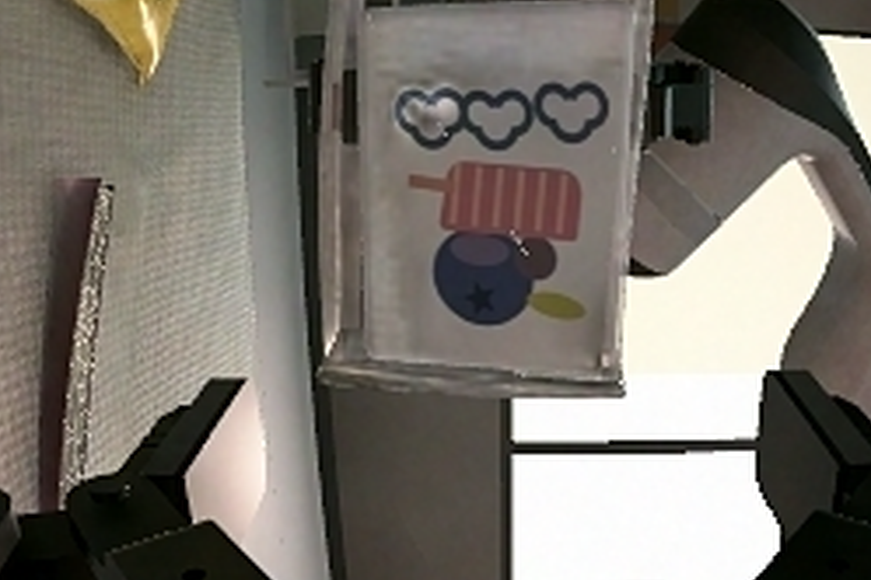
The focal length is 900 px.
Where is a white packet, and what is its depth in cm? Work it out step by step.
Position in the image: (508, 267)
Endpoints: (322, 129), (639, 144)
Apparent size = √((639 − 322)² + (144 − 129)²) = 317 px
True size ≈ 8.6 cm
Depth = focal length × true size / apparent size = 900 × 8.6 / 317 = 24.4 cm
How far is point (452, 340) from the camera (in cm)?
25.4
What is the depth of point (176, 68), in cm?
65.0
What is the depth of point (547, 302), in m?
0.249
